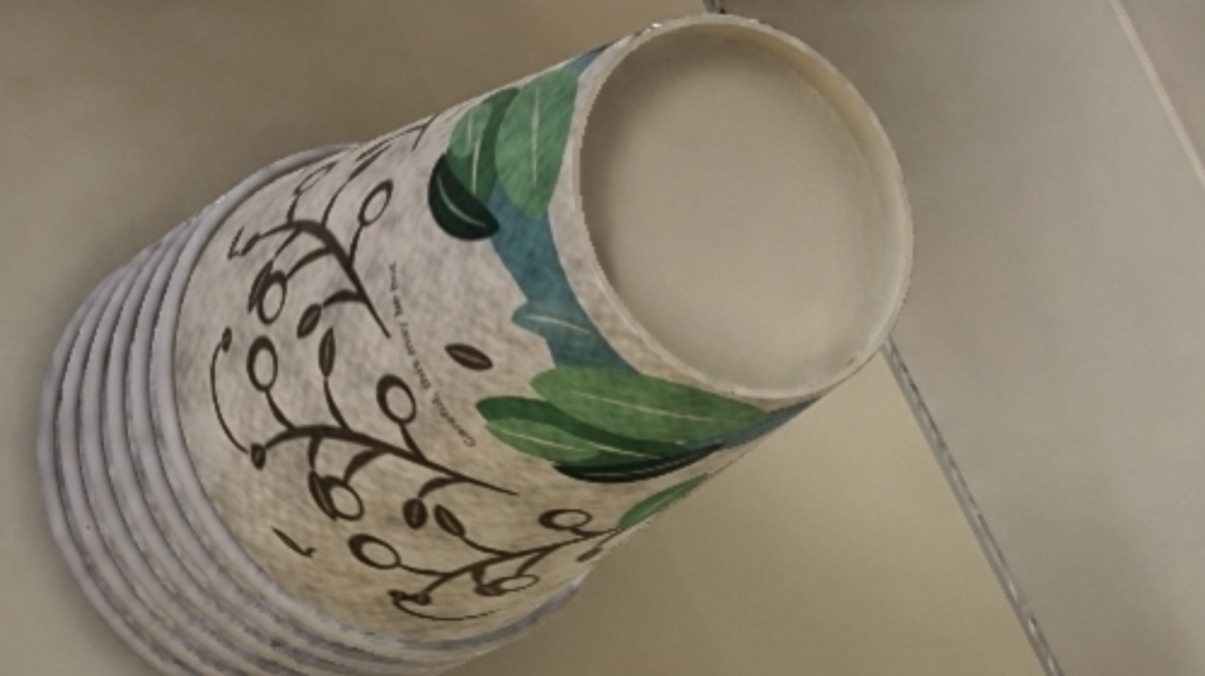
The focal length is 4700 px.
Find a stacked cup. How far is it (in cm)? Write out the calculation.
Location: (358, 377)
Endpoints: (459, 104), (620, 547)
Apparent span = √((620 − 459)² + (547 − 104)²) = 471 px
Real span ≈ 7.5 cm
Depth = focal length × real span ÷ apparent span = 4700 × 7.5 ÷ 471 = 74.8 cm
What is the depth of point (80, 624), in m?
0.801
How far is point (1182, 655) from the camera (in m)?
0.880
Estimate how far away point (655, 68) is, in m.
0.697
